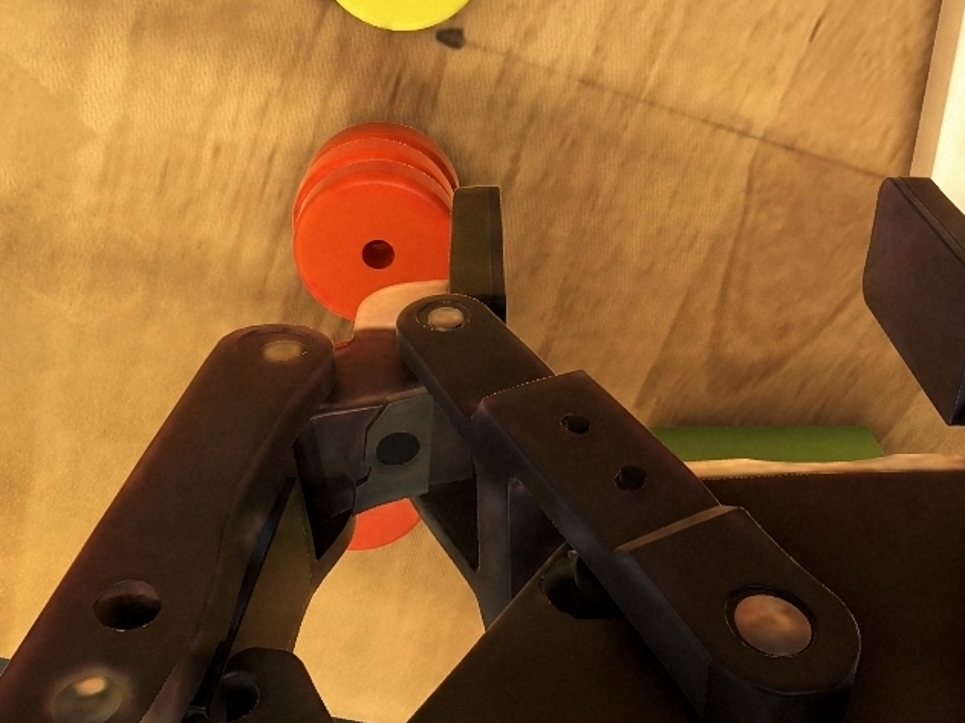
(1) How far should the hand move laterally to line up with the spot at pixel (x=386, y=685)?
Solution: left by 6.4 cm
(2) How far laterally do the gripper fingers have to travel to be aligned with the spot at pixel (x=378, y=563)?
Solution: left by 6.3 cm
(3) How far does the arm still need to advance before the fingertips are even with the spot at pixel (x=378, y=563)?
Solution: approx. 8.1 cm
